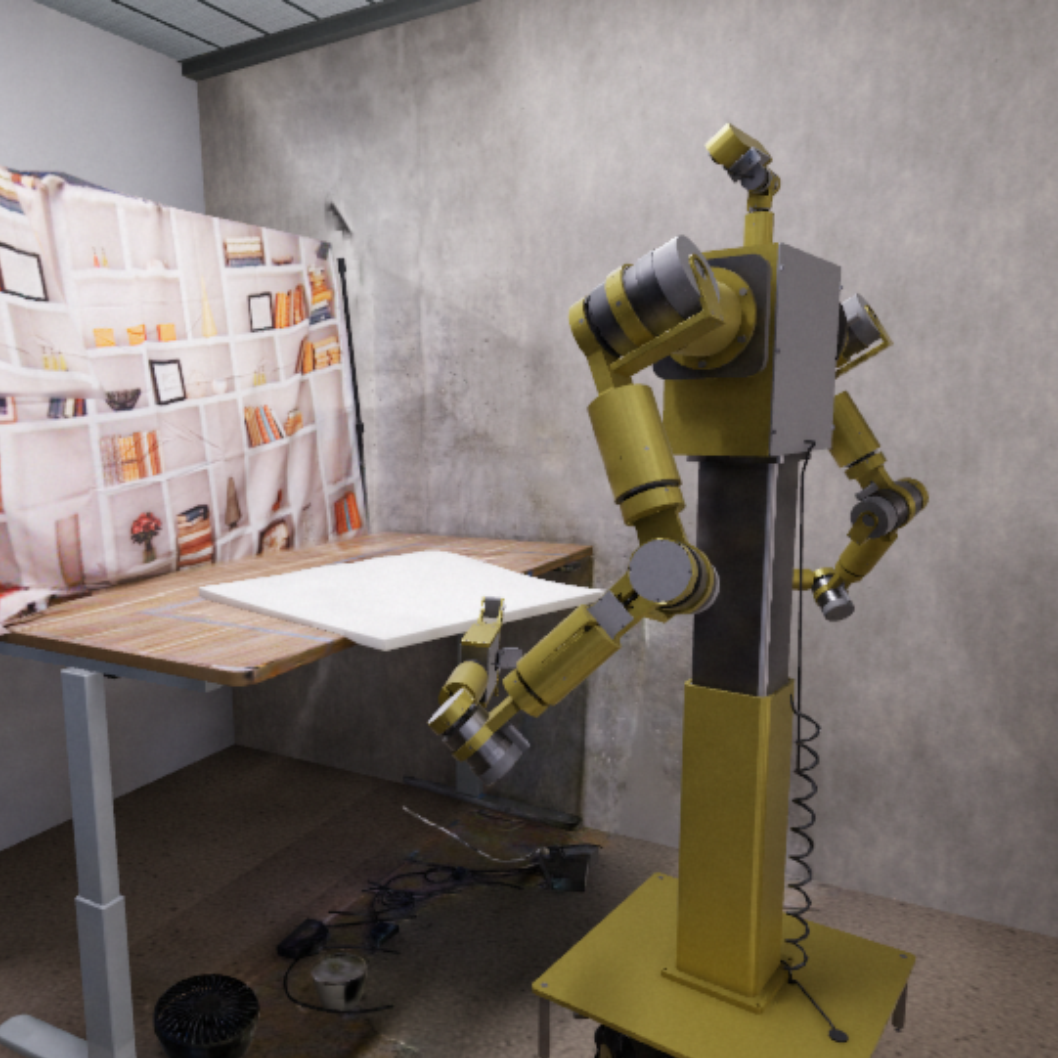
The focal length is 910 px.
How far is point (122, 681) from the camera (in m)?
3.048
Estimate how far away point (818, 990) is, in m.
1.543
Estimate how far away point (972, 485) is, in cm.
213.1
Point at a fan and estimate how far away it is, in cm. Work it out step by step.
Position in the image: (227, 1012)
Edge pixels: (153, 1022), (258, 1022)
Size in pixels = 258 - 153 = 105 px
Actual size ≈ 20.3 cm
Distance = focal length * actual size / size in pixels = 910 * 20.3 / 105 = 175.9 cm
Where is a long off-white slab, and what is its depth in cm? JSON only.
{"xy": [407, 589], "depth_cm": 194.9}
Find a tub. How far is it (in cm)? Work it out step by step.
Position in the image: (349, 972)
Edge pixels: (339, 952), (339, 1011)
Size in pixels = 1011 - 952 = 59 px
Actual size ≈ 12.2 cm
Distance = focal length * actual size / size in pixels = 910 * 12.2 / 59 = 188.2 cm
